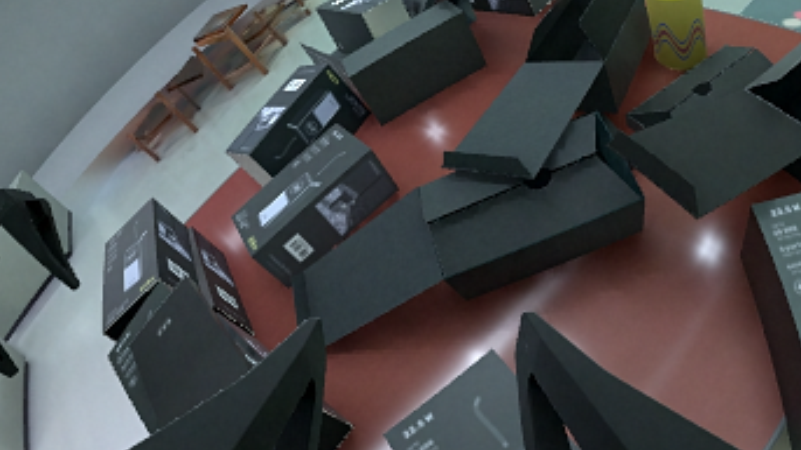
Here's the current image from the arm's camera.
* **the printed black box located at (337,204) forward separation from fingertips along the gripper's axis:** 39.6 centimeters.
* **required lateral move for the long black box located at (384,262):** Left.
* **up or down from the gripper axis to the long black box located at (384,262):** Down.
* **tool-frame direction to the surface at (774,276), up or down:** Down.
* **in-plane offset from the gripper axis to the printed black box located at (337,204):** 8.8 centimeters left; 17.2 centimeters down.
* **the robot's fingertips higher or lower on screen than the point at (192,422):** Higher.
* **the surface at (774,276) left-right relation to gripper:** Right.
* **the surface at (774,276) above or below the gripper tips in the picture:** Above.
